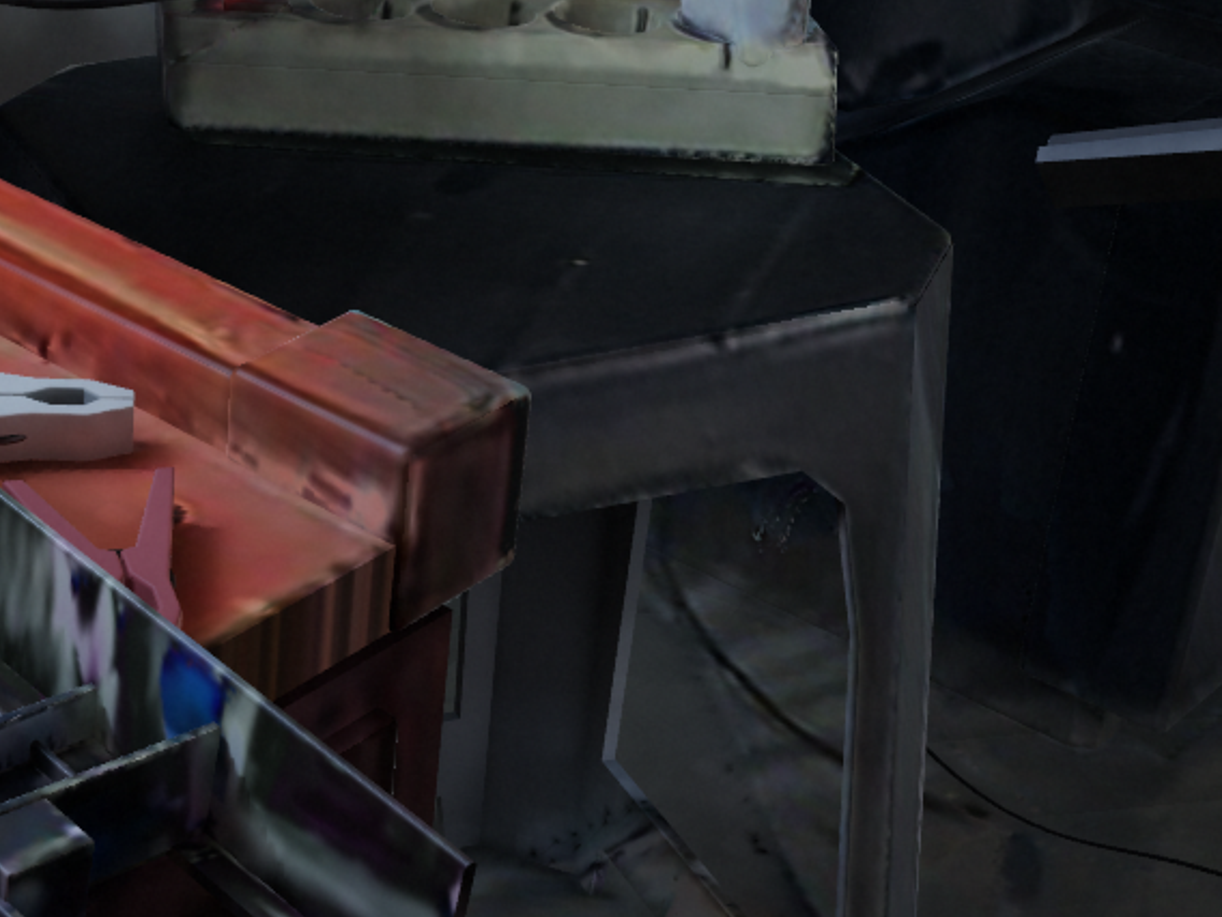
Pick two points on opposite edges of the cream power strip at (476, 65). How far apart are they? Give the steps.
Actual size ≈ 23.5 cm
Edges: (157, 48), (836, 86)
Apparent size = sqrt((836 - 157)^2 + (86 - 48)^2) = 680 px
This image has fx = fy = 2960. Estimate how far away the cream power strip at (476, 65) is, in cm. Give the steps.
Depth = focal length * actual size / apparent size = 2960 * 23.5 / 680 = 102.3 cm
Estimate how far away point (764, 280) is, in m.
0.971
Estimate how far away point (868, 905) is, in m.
1.072
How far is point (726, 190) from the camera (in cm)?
103.4
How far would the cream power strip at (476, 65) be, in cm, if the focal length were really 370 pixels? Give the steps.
Depth = focal length * actual size / apparent size = 370 * 23.5 / 680 = 12.8 cm
